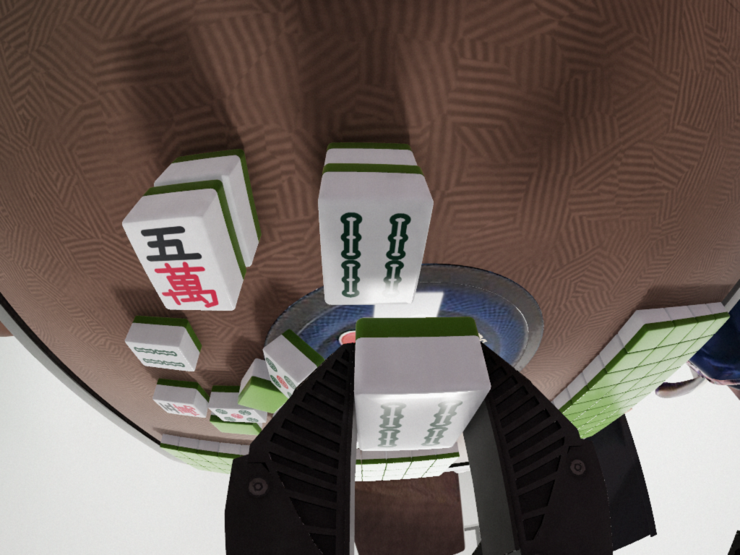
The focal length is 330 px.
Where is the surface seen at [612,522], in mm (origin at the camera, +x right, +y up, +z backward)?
(844, -855, -697)

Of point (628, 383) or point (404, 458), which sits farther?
point (404, 458)

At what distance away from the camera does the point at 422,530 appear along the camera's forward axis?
3.278 ft

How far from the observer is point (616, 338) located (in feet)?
0.850

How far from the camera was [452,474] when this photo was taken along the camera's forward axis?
1073 millimetres

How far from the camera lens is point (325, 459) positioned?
7.1 centimetres

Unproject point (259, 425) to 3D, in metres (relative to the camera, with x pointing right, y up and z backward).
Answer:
(-0.120, -0.160, -0.319)

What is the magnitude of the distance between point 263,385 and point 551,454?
0.707ft

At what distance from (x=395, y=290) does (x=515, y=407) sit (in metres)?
0.062

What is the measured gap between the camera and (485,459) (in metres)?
0.077

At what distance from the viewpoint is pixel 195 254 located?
108 mm

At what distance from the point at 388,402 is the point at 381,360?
11 mm

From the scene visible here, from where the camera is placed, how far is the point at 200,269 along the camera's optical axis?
0.113 m

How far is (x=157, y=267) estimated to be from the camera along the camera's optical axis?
4.36 inches

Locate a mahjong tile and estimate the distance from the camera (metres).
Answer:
(180, 253), 0.107 metres

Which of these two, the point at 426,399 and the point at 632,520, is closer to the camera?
the point at 426,399

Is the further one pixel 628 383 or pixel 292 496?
pixel 628 383

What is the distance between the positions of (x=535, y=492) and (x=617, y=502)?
4.288 ft
